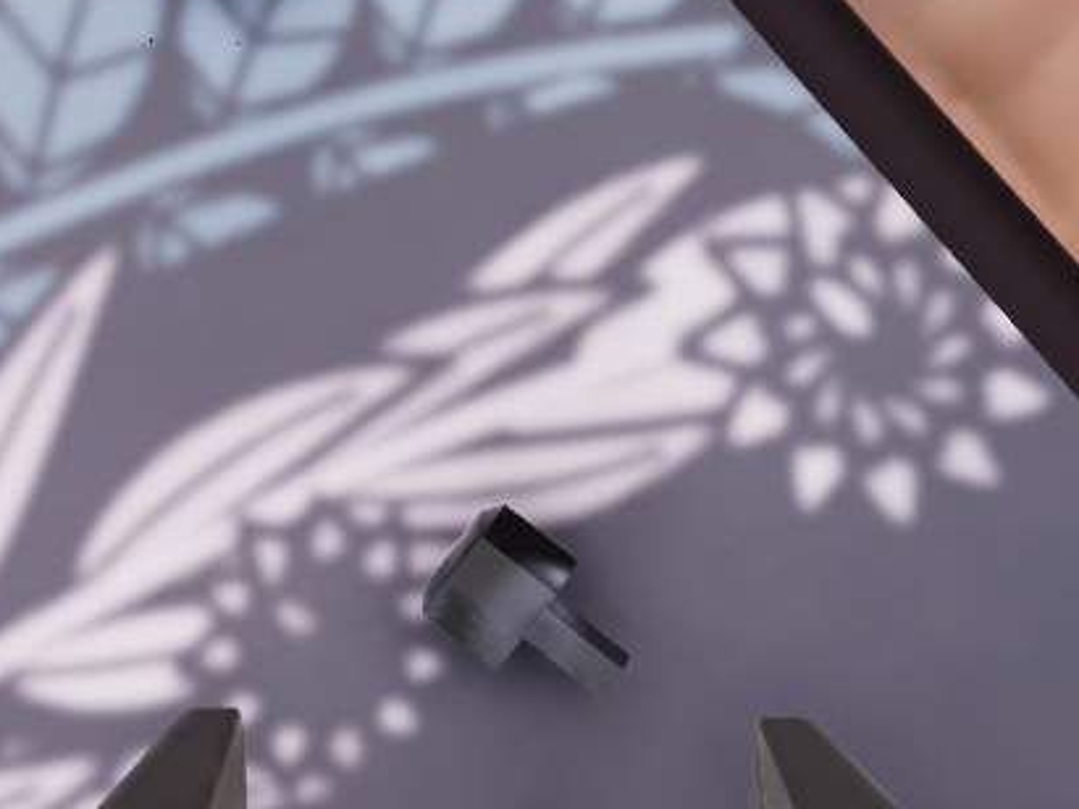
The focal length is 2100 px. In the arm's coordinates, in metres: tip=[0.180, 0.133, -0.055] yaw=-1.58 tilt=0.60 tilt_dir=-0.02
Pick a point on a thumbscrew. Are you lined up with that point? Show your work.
Thumbscrew: at (526, 568)
Going straight down, the gripper lands at: (482, 721)
Gap right in the image ≈ 0.003 m
Gap up in the image ≈ 0.012 m
Image right, in the arm's axes = (cos(yaw), sin(yaw)) = (cos(-1.58), sin(-1.58)) = (-0.009, -1.000)
Image up, in the arm's axes = (-sin(yaw), cos(yaw)) = (1.000, -0.009)
Move = gap right · image right + gap up · image up = 0.003 · (-0.009, -1.000) + 0.012 · (1.000, -0.009) = (0.012, -0.003) m
New position = tip + move = (0.180, 0.133) + (0.012, -0.003) = (0.192, 0.130) m
Distance to move = √(0.012² + (-0.003)²) = 0.012 m
Lined up (within 0.02 m)? 0.012 < 0.02, so yes
